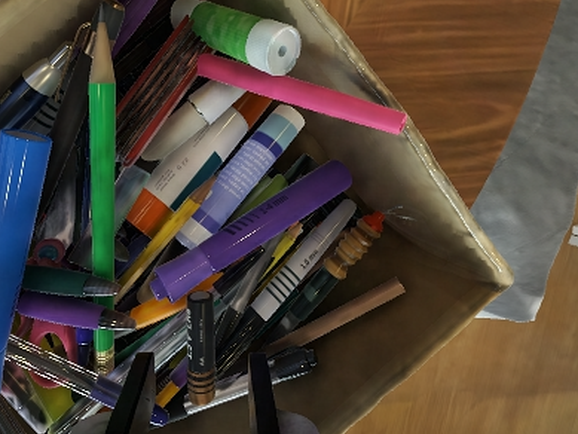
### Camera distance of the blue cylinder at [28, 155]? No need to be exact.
11 cm

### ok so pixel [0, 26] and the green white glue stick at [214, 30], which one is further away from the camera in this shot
The green white glue stick at [214, 30]

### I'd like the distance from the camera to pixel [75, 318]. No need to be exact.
14 cm

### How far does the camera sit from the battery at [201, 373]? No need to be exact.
17 cm

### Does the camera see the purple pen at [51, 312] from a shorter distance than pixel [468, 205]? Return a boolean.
True

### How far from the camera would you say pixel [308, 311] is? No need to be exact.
21 cm

